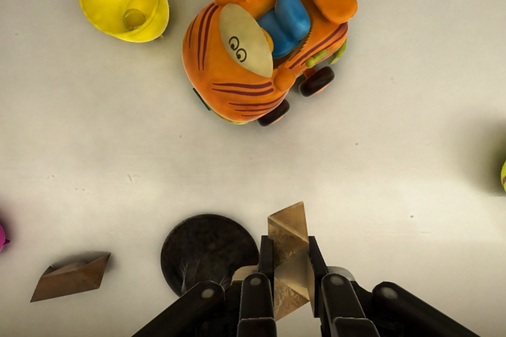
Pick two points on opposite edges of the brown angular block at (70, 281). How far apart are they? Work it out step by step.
True size ≈ 2.6 cm
Opposite edges: (67, 265), (73, 293)
Apparent size = √((73 - 67)² + (293 - 265)²) = 29 px
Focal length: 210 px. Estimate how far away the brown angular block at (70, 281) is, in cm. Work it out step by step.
Depth = focal length · true size / apparent size = 210 · 2.6 / 29 = 18.8 cm
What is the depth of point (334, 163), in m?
0.195
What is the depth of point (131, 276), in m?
0.209
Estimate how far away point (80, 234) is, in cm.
20.7
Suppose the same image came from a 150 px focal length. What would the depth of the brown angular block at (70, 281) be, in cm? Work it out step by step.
Depth = focal length · true size / apparent size = 150 · 2.6 / 29 = 13.4 cm
